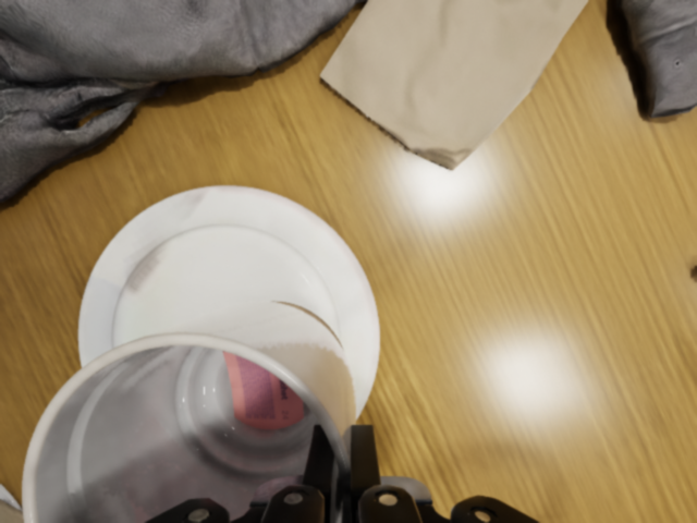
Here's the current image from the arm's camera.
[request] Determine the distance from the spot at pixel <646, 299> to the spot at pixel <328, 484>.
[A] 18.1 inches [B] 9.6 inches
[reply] [B] 9.6 inches
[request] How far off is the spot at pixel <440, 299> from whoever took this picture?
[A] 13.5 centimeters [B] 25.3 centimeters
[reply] [B] 25.3 centimeters
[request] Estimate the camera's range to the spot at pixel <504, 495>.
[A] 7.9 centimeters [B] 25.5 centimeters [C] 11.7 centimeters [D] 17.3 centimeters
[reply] [B] 25.5 centimeters
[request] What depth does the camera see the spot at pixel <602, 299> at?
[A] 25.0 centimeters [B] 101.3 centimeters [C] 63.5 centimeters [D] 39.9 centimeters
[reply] [A] 25.0 centimeters
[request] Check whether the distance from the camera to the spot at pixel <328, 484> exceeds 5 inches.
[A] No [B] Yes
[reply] [A] No
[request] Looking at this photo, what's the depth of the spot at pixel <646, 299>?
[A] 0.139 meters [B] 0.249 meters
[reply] [B] 0.249 meters
